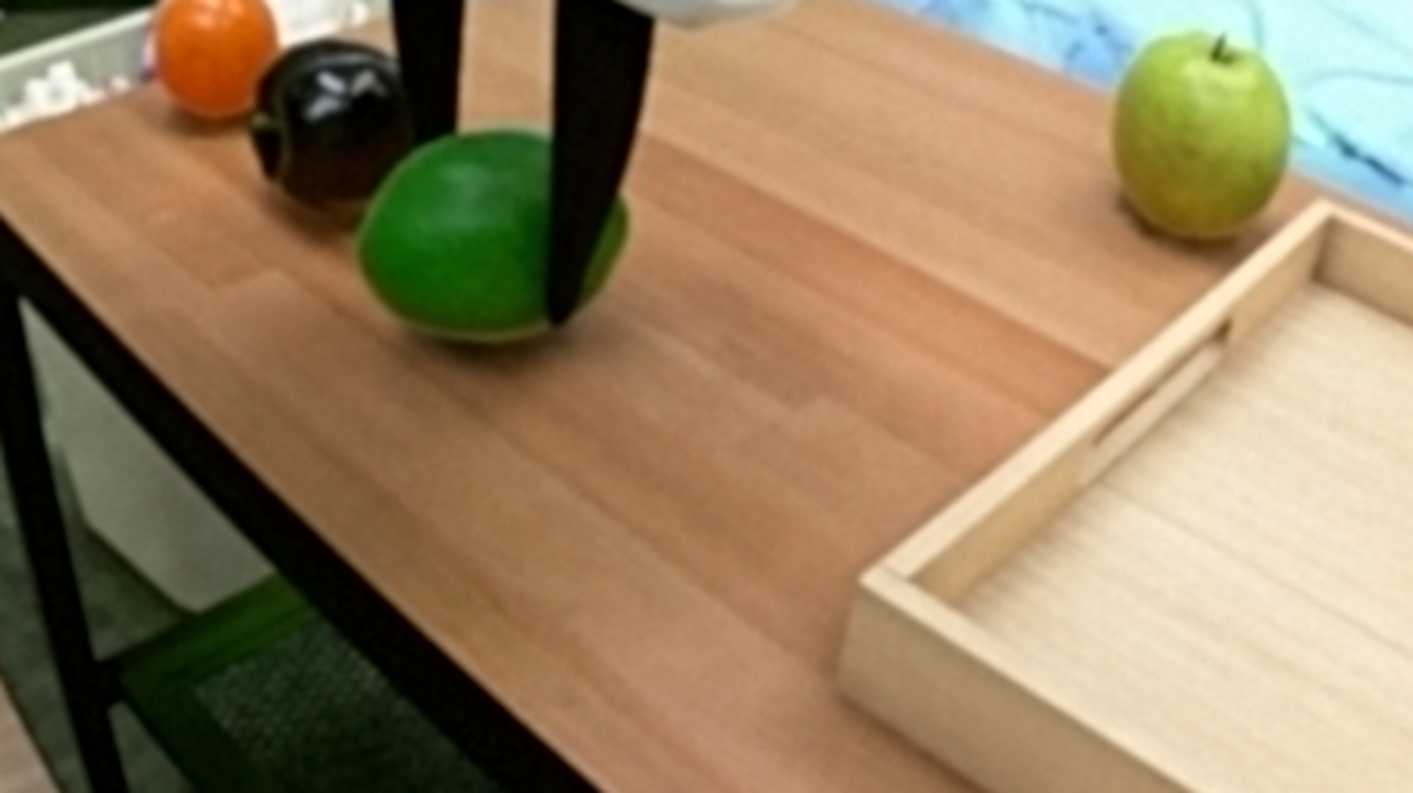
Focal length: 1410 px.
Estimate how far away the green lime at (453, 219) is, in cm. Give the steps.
Actual span ≈ 5.8 cm
Endpoints: (451, 334), (455, 135)
Apparent span = √((455 - 451)² + (334 - 135)²) = 199 px
Distance = focal length × actual span / apparent span = 1410 × 5.8 / 199 = 41.1 cm
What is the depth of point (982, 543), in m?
0.331
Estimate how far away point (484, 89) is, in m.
0.609
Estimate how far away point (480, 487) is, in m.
0.380
